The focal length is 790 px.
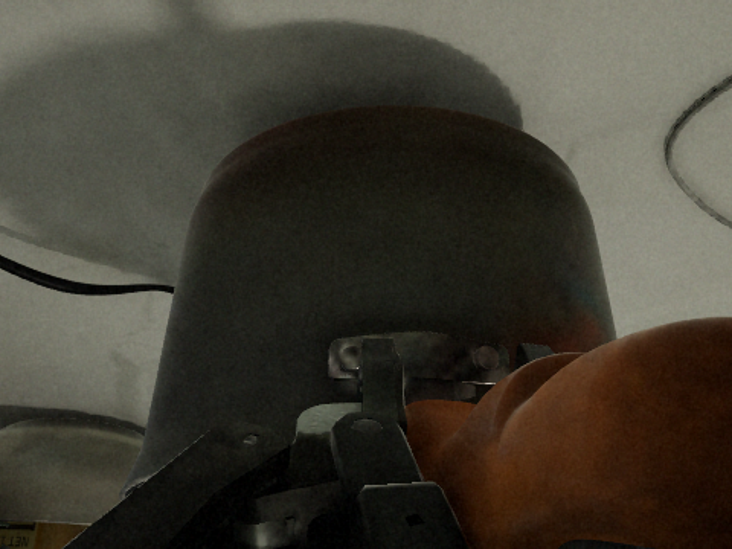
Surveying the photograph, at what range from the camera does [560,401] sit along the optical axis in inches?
2.07

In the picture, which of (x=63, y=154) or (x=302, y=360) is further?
(x=63, y=154)

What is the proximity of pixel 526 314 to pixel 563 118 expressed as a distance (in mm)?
138

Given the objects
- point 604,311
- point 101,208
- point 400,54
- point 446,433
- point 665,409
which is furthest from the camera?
point 101,208

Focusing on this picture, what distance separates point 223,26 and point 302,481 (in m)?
0.220

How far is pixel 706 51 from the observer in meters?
0.313

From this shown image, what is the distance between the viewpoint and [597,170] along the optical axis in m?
0.382

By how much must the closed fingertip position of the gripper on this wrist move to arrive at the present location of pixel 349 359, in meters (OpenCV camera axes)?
(-0.023, 0.000, 0.046)

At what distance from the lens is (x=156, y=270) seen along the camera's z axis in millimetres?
468

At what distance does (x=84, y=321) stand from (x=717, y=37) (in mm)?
415

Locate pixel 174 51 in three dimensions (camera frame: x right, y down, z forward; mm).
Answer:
(-75, -88, 307)

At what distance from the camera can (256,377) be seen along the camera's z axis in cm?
23.2

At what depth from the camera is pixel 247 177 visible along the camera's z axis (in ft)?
0.905

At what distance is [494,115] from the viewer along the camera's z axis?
1.132ft

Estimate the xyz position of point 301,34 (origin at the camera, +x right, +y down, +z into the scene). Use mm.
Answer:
(-25, -92, 301)

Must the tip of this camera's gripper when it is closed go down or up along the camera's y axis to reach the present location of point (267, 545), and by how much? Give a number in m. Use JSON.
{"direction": "down", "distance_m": 0.019}

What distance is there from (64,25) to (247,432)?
229 millimetres

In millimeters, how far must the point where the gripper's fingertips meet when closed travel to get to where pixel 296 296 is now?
79

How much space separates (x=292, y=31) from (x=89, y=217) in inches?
6.97

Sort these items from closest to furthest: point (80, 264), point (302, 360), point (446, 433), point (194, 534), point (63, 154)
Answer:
point (194, 534) → point (446, 433) → point (302, 360) → point (63, 154) → point (80, 264)

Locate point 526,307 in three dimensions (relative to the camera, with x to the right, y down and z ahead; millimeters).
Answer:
(49, 10, 243)

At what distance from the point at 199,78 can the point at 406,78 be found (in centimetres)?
8.5

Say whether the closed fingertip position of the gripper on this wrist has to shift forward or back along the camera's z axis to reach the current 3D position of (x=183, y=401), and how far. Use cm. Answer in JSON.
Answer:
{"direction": "forward", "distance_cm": 7.3}

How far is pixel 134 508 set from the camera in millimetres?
103

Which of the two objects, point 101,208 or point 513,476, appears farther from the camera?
point 101,208

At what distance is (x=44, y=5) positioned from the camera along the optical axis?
28.6 cm

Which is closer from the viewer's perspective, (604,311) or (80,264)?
(604,311)
